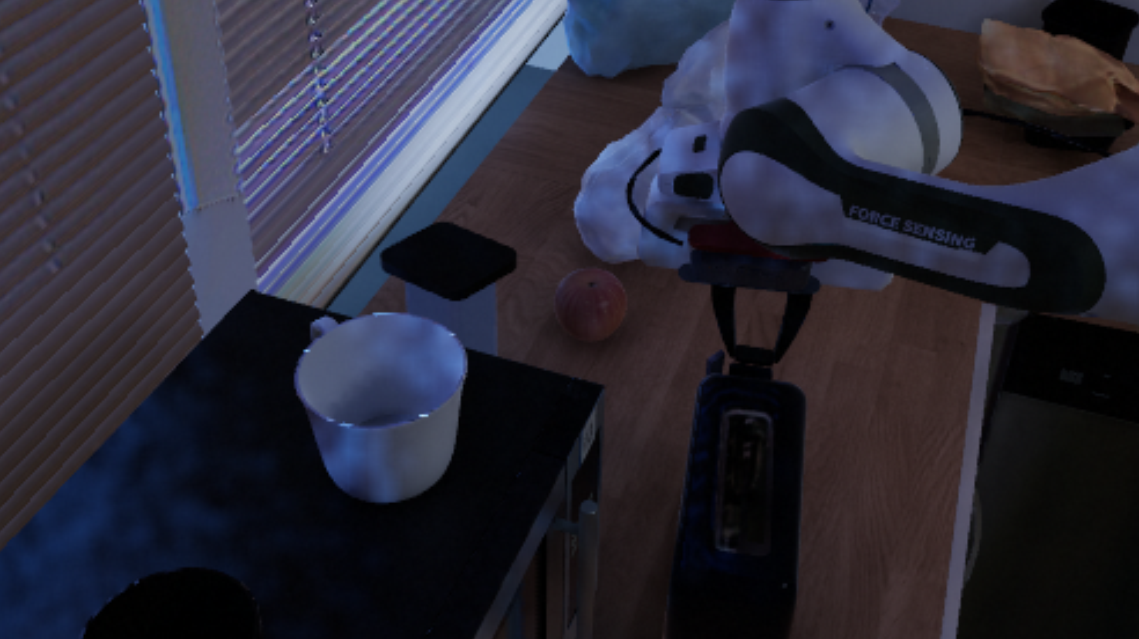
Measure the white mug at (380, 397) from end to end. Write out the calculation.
Physical size ≈ 12.2 cm
Edge pixels: (380, 312), (380, 501)
Apparent size = 501 - 312 = 189 px
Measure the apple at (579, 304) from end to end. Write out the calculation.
Physical size ≈ 7.6 cm
Edge pixels: (553, 304), (626, 304)
Apparent size = 626 - 553 = 73 px
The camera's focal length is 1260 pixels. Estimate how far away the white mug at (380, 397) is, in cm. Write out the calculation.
Depth = focal length × physical size / apparent size = 1260 × 12.2 / 189 = 81.3 cm
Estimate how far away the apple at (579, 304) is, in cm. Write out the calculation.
Depth = focal length × physical size / apparent size = 1260 × 7.6 / 73 = 131.2 cm
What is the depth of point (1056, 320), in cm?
152.1
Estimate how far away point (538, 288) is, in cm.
139.5
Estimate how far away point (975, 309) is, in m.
1.423
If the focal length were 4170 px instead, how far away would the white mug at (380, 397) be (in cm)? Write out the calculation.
Depth = focal length × physical size / apparent size = 4170 × 12.2 / 189 = 269.2 cm
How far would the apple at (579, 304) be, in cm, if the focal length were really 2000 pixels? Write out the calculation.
Depth = focal length × physical size / apparent size = 2000 × 7.6 / 73 = 208.2 cm
